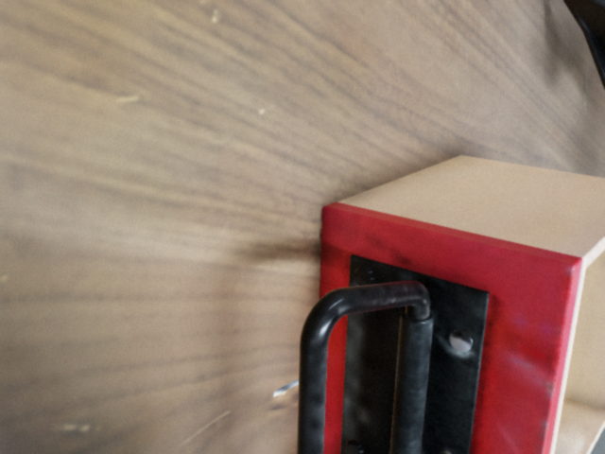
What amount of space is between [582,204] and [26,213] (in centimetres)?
19.8

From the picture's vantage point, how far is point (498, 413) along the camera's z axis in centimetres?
21.8

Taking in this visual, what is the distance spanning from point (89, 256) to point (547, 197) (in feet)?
0.59

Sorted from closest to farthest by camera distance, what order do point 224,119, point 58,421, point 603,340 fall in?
point 58,421 < point 224,119 < point 603,340

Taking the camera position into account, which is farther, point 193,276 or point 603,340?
point 603,340

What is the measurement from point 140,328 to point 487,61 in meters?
0.23

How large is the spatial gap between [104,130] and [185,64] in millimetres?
30

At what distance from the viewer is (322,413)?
18.7 cm

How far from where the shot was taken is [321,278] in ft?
0.82

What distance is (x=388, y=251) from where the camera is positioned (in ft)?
0.75

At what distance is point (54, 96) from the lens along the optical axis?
0.15 metres

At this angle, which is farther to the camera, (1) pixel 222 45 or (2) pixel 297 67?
(2) pixel 297 67

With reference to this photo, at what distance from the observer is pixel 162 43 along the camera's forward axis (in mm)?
168

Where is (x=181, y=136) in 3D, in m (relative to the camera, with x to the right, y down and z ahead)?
(-0.033, -0.024, 0.180)

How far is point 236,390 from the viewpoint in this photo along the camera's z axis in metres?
0.22

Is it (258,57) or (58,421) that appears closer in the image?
(58,421)

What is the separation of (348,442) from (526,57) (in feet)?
0.80

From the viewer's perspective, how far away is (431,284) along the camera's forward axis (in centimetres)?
22.0

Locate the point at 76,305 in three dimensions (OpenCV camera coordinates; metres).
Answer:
(-0.055, 0.019, 0.164)

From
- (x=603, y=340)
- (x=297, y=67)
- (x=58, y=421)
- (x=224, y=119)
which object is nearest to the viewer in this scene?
(x=58, y=421)

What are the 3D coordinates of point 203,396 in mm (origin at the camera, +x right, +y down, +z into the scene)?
(-31, 54, 211)

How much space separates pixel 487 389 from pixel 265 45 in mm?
130

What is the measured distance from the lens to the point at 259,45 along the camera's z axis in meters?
0.20
